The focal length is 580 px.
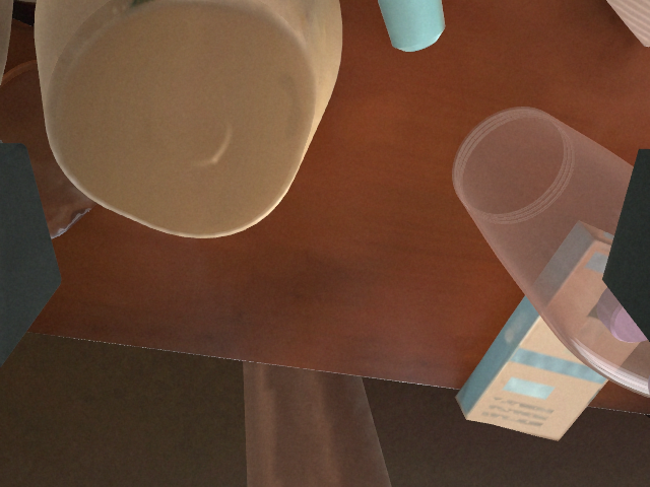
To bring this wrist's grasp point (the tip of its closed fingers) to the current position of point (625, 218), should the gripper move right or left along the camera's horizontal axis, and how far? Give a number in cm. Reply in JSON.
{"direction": "right", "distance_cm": 4.0}

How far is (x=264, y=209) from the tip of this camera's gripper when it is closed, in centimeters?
8.2

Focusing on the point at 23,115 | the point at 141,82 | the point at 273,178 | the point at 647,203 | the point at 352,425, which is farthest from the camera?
the point at 352,425

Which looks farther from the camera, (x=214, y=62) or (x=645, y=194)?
(x=214, y=62)

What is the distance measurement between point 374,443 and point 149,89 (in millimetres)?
659

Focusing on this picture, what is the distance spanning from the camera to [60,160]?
0.469 ft

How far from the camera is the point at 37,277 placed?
0.254 ft

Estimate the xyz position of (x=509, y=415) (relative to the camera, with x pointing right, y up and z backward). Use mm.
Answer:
(146, -136, -459)

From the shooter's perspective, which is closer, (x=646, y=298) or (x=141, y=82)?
(x=646, y=298)

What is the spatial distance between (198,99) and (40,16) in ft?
0.205

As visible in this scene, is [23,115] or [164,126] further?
[23,115]

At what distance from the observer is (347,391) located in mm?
768

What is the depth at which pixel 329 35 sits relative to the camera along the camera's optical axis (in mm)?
173

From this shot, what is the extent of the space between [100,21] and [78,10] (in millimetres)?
11

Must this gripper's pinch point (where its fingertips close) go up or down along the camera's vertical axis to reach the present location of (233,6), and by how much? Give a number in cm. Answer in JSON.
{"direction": "up", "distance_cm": 4.9}

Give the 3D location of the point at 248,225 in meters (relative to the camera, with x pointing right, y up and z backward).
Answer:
(-0.022, 0.005, -0.164)

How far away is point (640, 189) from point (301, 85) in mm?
89

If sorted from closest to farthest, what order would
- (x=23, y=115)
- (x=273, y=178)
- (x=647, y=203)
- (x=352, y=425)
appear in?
(x=647, y=203)
(x=273, y=178)
(x=23, y=115)
(x=352, y=425)

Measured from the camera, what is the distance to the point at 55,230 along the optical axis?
1.100 ft

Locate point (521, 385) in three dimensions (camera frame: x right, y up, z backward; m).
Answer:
(0.150, -0.108, -0.442)

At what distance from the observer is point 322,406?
2.380ft

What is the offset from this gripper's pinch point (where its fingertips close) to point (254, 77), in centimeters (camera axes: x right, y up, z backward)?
(-1.8, 3.6, -6.0)

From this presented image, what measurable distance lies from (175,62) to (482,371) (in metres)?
0.380

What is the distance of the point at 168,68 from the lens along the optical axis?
135mm

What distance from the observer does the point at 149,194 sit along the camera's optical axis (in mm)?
151

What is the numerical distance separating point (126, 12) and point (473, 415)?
407 mm

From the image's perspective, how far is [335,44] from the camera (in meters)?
0.186
